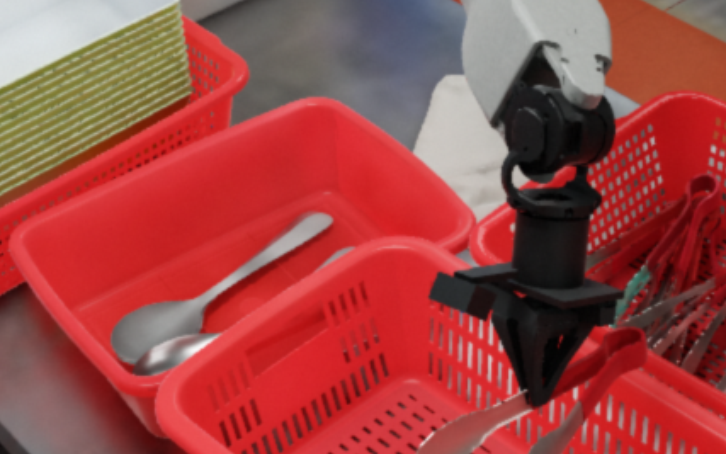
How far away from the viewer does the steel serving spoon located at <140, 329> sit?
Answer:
1.92 meters
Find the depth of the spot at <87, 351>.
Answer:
1.75 meters
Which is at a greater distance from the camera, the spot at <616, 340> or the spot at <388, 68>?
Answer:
The spot at <388, 68>
